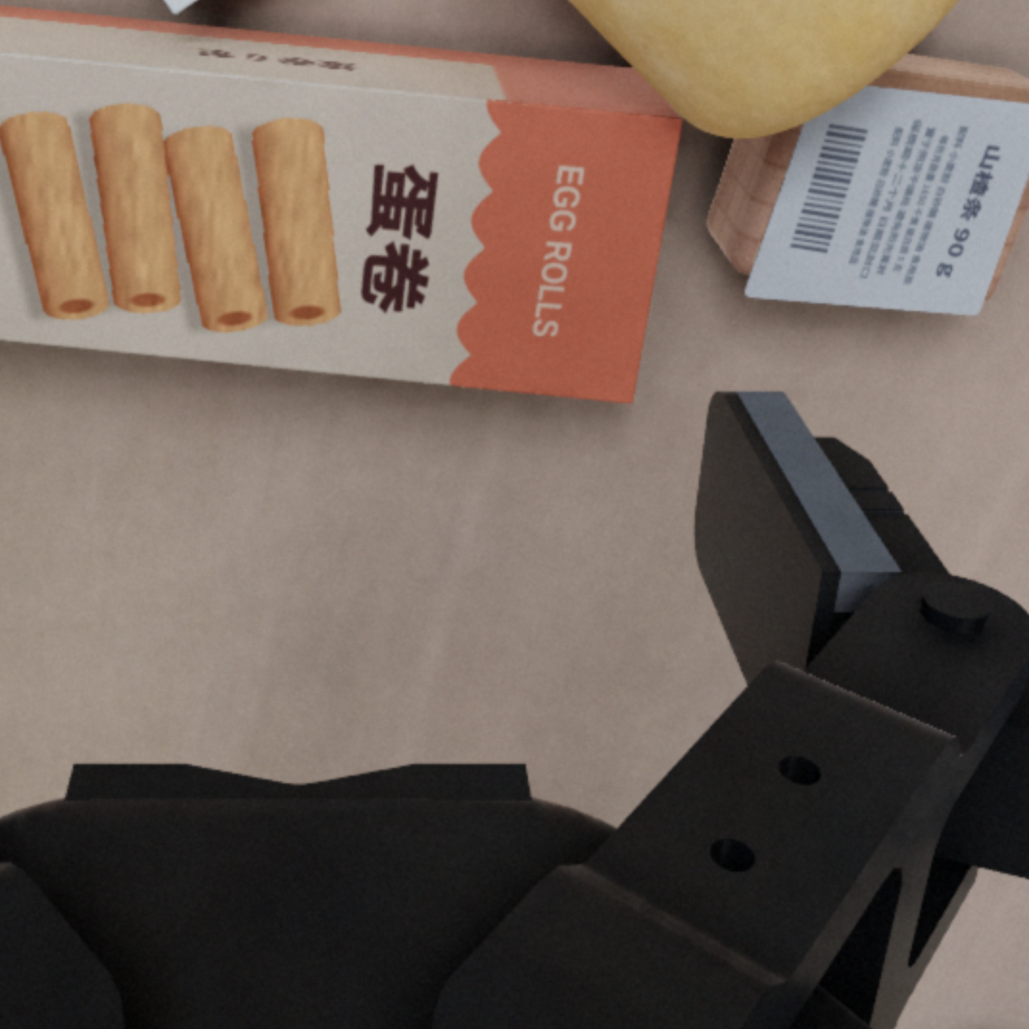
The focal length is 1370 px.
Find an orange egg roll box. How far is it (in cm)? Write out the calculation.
Location: (152, 244)
Opposite edges: (237, 364), (270, 32)
Apparent span = sqrt((270 - 237)**2 + (364 - 32)**2) = 334 px
Actual span ~ 9.6 cm
Distance = focal length * actual span / apparent span = 1370 * 9.6 / 334 = 39.4 cm
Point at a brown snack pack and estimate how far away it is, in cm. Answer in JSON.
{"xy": [899, 237], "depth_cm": 39.3}
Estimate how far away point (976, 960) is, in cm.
57.0
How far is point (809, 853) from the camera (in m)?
0.077
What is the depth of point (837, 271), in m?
0.398
